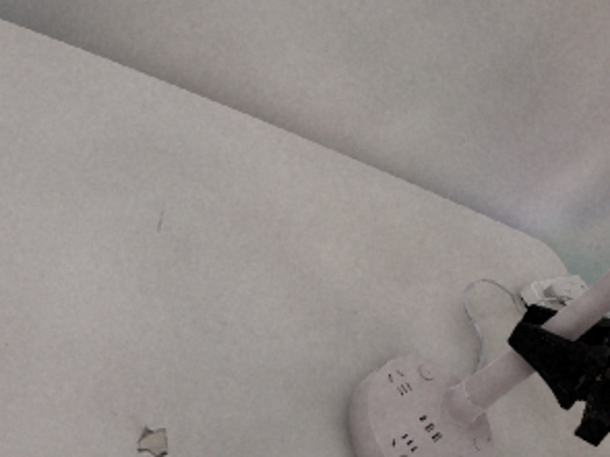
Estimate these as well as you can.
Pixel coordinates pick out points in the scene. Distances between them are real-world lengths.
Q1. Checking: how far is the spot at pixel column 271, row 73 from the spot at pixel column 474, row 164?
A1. About 37.4 centimeters

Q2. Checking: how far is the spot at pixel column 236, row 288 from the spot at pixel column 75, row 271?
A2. About 14.5 centimeters

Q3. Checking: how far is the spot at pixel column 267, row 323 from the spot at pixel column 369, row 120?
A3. About 38.6 centimeters

